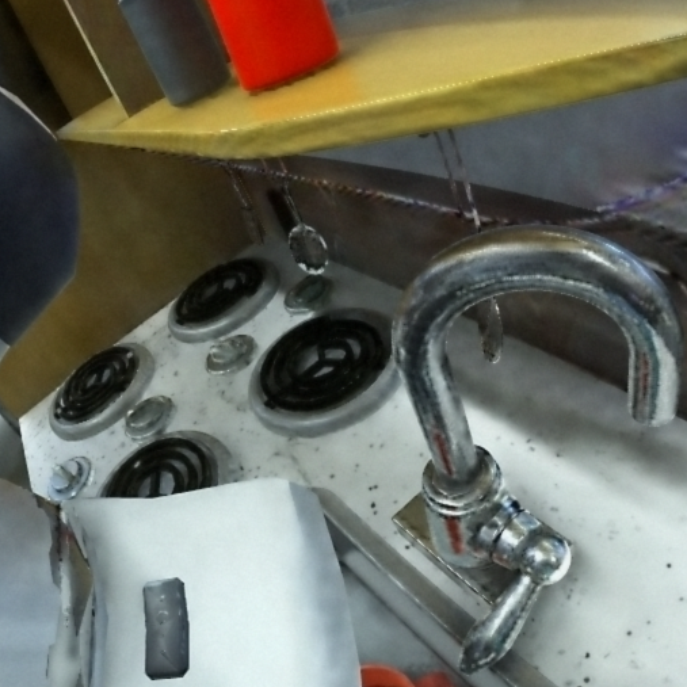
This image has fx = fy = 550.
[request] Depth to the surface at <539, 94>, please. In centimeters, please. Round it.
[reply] 9
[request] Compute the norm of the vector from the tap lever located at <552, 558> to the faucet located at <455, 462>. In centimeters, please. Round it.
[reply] 6
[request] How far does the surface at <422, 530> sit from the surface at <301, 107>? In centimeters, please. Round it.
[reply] 23
